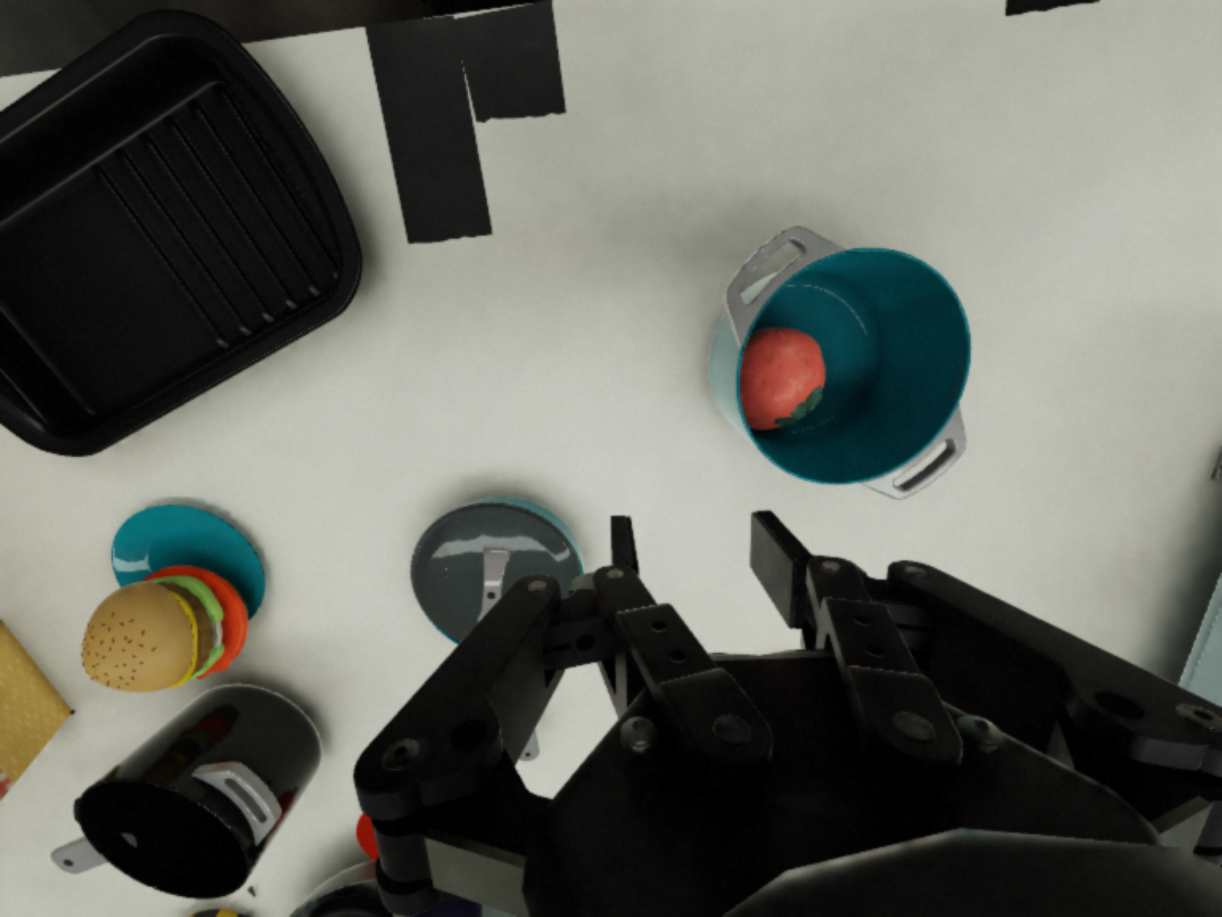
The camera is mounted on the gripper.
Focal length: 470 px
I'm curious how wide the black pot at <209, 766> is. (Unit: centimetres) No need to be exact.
~11 cm
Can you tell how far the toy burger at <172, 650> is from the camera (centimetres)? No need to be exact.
~29 cm
